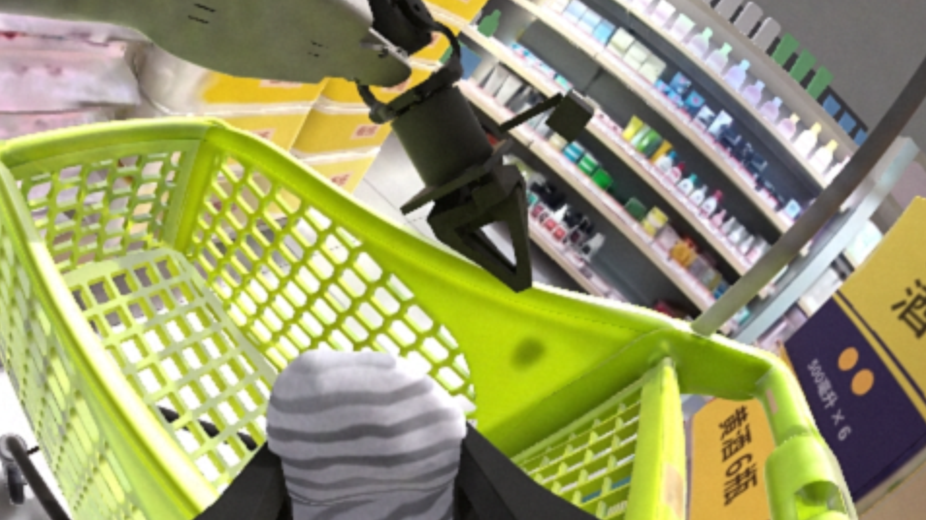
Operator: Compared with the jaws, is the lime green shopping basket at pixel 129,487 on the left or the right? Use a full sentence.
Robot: To grasp the lime green shopping basket at pixel 129,487, the jaws have to slide left.
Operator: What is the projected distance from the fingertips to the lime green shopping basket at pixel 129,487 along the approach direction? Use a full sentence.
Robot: The approach depth from the fingertips to the lime green shopping basket at pixel 129,487 is about 6.2cm.
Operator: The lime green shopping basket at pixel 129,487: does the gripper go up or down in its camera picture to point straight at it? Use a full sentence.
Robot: From the wrist cam's viewpoint, getting the tool on the lime green shopping basket at pixel 129,487 means going down.
